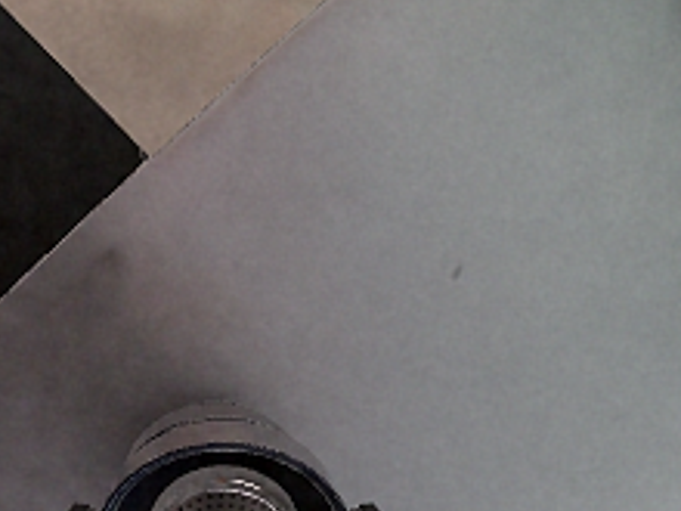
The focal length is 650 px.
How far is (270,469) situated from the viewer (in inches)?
6.82

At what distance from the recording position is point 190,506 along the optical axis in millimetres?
160

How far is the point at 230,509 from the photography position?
0.161 metres

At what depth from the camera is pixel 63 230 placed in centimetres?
49.8

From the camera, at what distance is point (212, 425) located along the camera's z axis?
0.545 ft

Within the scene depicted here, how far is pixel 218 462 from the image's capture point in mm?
171
